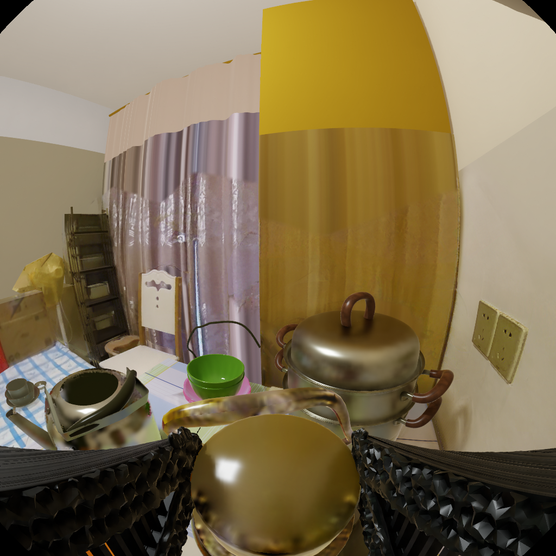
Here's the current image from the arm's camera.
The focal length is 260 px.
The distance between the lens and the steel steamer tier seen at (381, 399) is 34 centimeters.
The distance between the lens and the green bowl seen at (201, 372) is 65 centimeters.
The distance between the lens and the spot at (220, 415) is 11 centimeters.
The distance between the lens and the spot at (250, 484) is 5 centimeters.
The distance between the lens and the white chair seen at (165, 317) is 152 centimeters.
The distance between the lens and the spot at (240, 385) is 60 centimeters.
